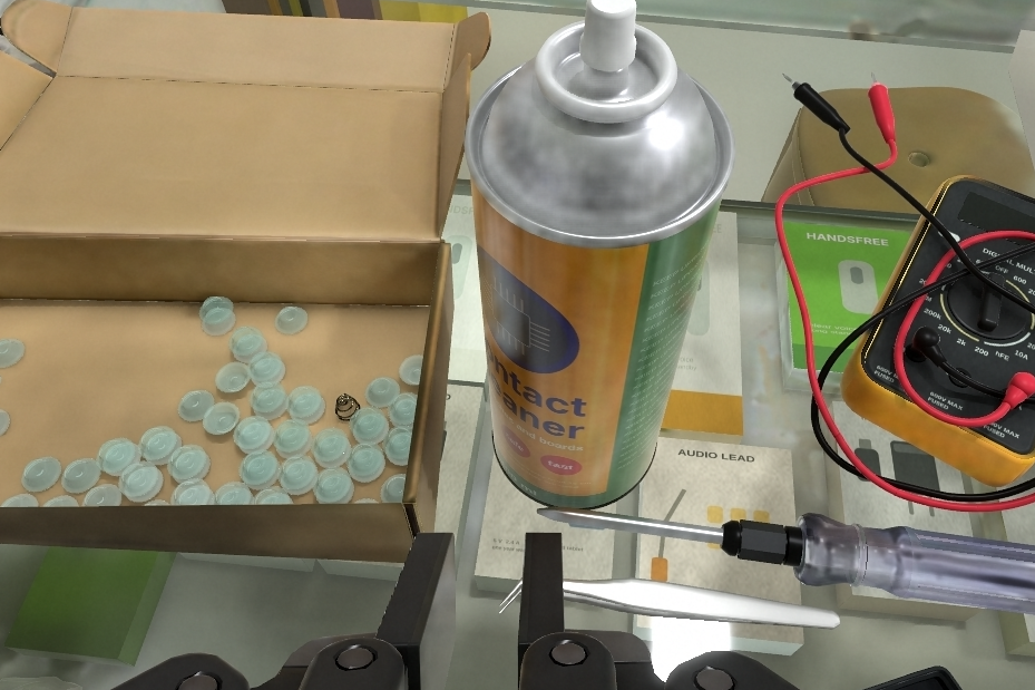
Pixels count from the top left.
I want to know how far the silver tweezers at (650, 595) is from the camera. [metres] 0.276 m
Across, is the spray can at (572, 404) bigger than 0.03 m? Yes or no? yes
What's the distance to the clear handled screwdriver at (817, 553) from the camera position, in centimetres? 27.2 cm
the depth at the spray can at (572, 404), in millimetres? 237 mm
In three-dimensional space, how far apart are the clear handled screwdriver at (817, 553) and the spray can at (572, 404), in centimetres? 10.4 cm
